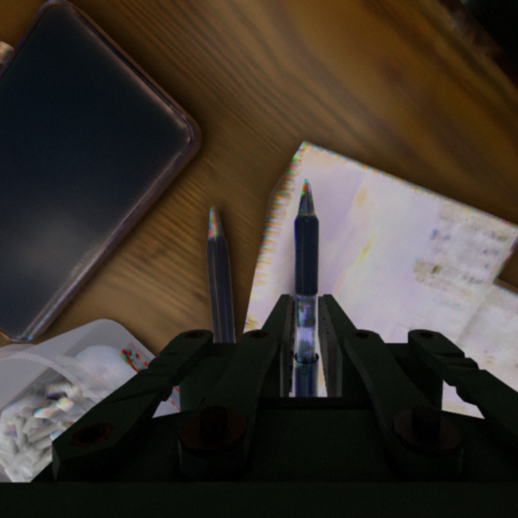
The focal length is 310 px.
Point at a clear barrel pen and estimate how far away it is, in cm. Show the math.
Pixel: (303, 273)
Opposite edges: (306, 179), (306, 364)
Size in the image = 364 - 179 = 185 px
Real size ~ 10.0 cm
Distance from the camera = focal length * real size / size in the image = 310 * 10.0 / 185 = 16.8 cm
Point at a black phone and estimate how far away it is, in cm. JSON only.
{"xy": [28, 243], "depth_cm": 16.4}
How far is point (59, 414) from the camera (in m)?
0.170
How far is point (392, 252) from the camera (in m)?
0.174
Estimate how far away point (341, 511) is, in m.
0.034
